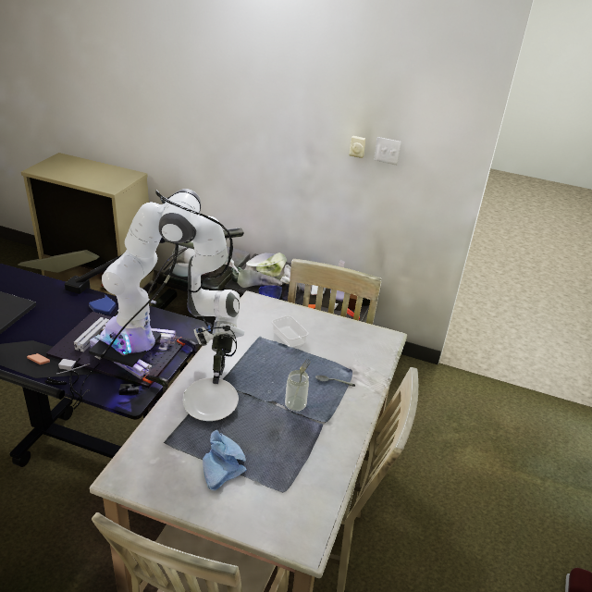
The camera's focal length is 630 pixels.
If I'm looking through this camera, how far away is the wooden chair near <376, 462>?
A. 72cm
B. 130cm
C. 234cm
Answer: C. 234cm
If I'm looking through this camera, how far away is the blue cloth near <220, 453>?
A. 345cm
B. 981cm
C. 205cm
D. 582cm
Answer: C. 205cm
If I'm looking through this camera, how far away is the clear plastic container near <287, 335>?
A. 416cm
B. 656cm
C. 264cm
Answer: C. 264cm
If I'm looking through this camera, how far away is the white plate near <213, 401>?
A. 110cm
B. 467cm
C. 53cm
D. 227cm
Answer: D. 227cm
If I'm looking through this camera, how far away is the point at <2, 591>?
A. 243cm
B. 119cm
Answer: A. 243cm
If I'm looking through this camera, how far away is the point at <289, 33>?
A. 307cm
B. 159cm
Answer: A. 307cm
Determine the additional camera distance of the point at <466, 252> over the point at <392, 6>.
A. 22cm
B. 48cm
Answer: B. 48cm
